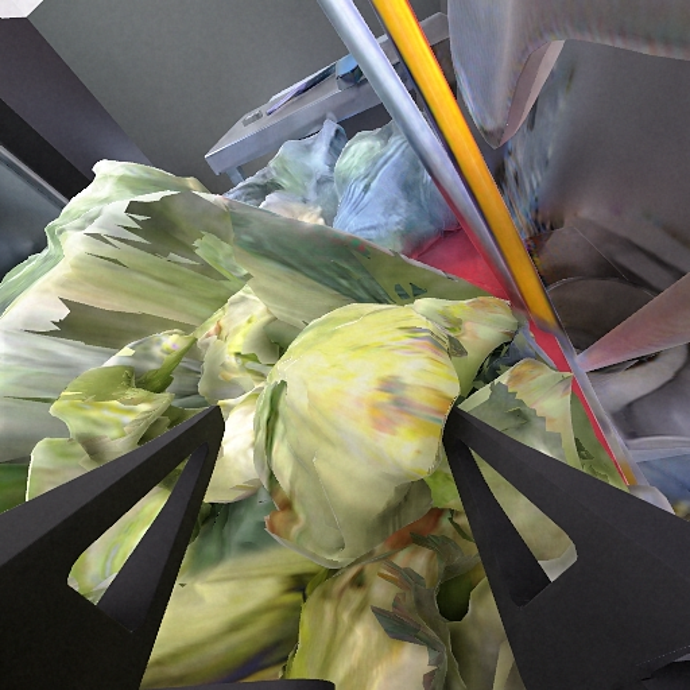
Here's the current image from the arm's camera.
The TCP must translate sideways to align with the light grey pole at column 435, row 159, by 13.5 centimeters to the right.
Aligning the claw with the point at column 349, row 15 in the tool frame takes 2.6 centimeters to the right and 27.4 centimeters up.
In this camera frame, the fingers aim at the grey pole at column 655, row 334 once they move up.
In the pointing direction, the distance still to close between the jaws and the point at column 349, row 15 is 33.4 centimeters.
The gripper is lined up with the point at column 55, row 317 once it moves 22.0 centimeters to the left and 0.7 centimeters up.
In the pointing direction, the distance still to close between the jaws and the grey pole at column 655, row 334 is 2.6 centimeters.
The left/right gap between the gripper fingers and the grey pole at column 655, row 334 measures 17.2 centimeters to the right.
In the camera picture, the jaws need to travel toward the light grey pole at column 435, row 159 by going up.
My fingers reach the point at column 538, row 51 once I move 15.0 centimeters to the right, 18.0 centimeters up and 16.2 centimeters forward.
